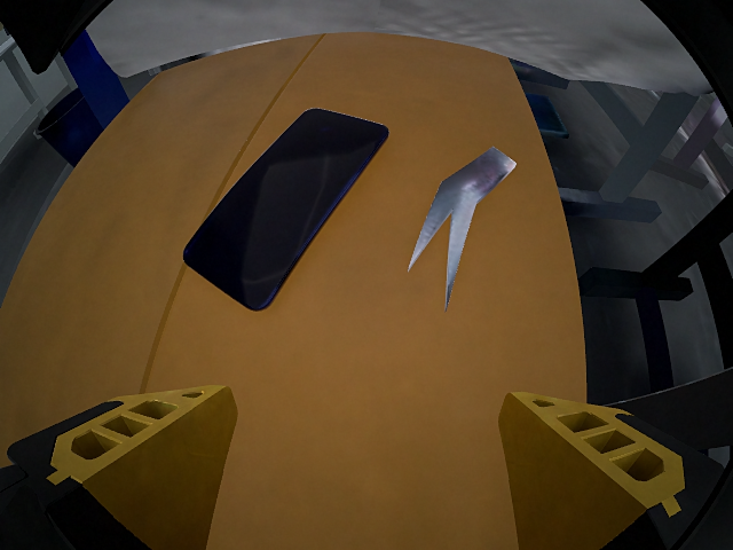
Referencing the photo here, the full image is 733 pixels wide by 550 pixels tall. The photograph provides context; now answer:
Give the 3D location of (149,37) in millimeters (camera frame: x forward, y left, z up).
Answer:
(207, 225, 246)

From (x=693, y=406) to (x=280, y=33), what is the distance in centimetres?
49.0

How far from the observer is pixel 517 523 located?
0.213ft

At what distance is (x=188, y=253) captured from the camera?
0.611 ft

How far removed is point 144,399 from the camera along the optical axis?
0.224 ft

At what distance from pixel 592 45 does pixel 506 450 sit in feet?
1.144

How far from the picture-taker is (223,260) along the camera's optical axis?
18.2 centimetres

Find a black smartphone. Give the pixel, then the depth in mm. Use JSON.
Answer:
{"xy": [306, 155], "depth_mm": 217}

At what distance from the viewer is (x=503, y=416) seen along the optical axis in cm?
8.7

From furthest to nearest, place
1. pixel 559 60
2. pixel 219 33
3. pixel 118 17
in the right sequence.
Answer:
1. pixel 559 60
2. pixel 219 33
3. pixel 118 17

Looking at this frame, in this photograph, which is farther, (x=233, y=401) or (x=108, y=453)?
(x=233, y=401)

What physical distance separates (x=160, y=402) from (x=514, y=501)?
10.5 centimetres

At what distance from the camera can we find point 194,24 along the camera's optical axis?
0.213 m

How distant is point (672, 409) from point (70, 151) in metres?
1.724

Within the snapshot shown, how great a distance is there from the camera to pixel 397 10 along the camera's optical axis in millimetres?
243

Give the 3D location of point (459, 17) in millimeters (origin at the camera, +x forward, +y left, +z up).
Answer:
(234, -93, 257)

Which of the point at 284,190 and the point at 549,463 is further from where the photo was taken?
the point at 284,190

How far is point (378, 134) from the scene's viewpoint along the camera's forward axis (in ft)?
0.728
